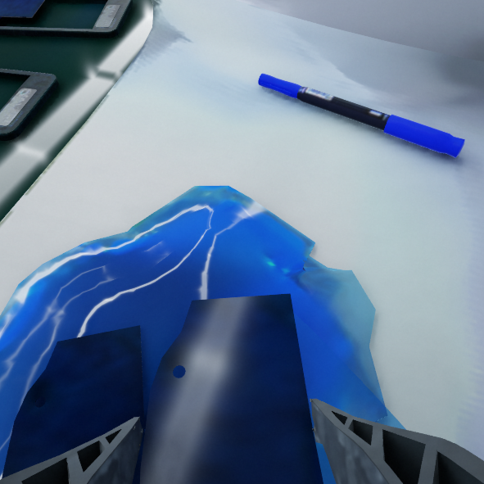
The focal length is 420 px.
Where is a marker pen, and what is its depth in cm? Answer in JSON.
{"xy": [288, 89], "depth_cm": 28.6}
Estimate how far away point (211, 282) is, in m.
0.182
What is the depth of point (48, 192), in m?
0.236
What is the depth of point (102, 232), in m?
0.219
